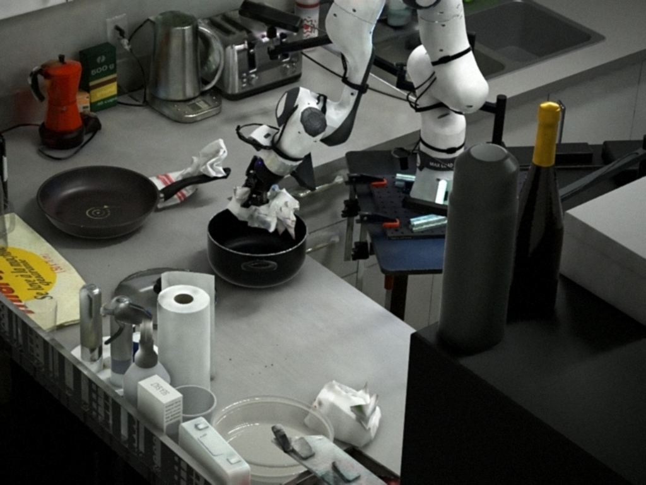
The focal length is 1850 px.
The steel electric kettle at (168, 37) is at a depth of 5.13 m.
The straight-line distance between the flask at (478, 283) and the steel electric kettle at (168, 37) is 2.44 m.
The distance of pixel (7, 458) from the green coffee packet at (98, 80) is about 1.13 m.
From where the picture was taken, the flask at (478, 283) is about 2.88 m away.
